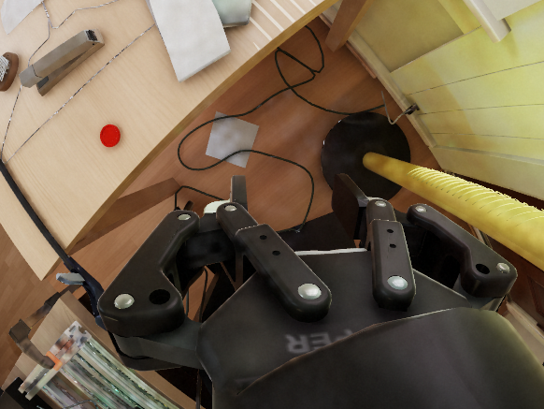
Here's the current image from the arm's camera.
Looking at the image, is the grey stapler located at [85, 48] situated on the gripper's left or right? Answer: left
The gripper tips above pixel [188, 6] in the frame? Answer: no
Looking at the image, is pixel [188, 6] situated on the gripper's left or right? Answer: left
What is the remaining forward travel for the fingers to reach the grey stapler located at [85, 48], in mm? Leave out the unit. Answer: 260
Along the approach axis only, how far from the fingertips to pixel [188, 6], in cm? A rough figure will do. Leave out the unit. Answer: 24
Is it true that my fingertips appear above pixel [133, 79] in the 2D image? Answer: no
